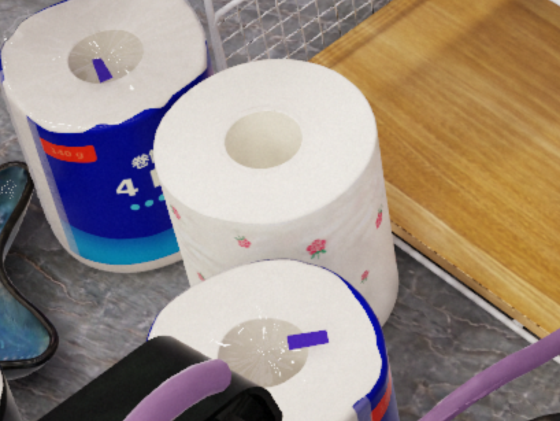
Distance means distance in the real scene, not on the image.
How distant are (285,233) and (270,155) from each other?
7.9 cm

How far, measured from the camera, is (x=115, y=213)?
3.181 ft

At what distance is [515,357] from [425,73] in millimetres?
476

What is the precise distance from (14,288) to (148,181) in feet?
0.29

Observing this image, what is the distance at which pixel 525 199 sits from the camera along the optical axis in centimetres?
98.4

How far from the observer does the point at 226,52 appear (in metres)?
1.12

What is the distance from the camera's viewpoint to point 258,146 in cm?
93.0

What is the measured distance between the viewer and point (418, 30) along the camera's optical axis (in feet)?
3.56

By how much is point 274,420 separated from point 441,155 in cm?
57.6

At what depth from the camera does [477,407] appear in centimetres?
91.5

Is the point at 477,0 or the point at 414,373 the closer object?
the point at 414,373

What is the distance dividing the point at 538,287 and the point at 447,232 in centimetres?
6.2

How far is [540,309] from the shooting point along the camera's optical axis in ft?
3.06

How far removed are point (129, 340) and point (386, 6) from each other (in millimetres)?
269

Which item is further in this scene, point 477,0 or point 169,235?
point 477,0

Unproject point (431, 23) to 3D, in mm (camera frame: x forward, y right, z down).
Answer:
(1087, 90, -110)

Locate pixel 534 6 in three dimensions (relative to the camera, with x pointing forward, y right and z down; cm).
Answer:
(108.5, 15.0, -12.0)

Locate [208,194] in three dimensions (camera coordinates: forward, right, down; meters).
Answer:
(0.880, -0.034, -0.008)

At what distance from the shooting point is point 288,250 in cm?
87.7

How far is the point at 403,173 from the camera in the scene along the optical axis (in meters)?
1.01
